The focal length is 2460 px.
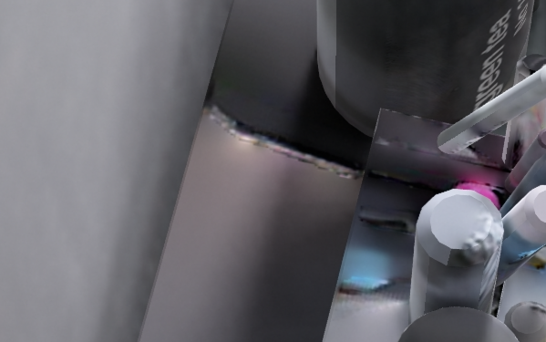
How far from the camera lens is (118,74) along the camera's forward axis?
81.1cm

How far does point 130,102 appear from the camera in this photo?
2.773ft

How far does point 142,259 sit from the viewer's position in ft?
3.050

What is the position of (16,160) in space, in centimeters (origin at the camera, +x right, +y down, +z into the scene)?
(-7.0, -0.3, 67.4)

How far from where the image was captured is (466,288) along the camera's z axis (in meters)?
0.682

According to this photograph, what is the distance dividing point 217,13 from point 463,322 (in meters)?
0.364

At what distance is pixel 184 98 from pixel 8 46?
331 mm

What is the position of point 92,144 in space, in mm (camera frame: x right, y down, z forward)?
(-58, -8, 785)

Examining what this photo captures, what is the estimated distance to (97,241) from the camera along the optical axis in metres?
0.823

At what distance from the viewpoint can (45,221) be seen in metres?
0.727

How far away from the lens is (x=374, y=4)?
76.5 centimetres

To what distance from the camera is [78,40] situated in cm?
73.4

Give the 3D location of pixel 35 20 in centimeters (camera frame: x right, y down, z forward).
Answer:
(-6.5, -4.1, 66.8)

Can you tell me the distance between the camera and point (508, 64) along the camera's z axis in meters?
0.816
